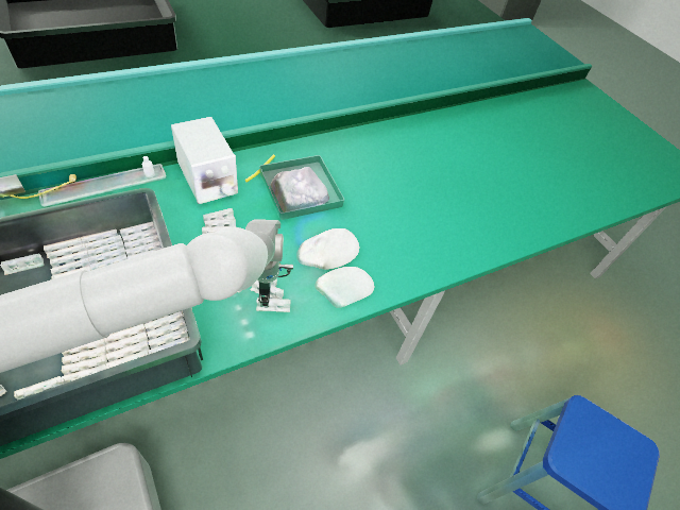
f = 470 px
The range from the camera to the white box @ (216,164) is 1.35 m.
As the crow flies, the white box @ (216,164) to the point at (38,34) is 0.96 m.
Between the point at (262,174) and the point at (481,159), the one lying at greater depth is the point at (481,159).
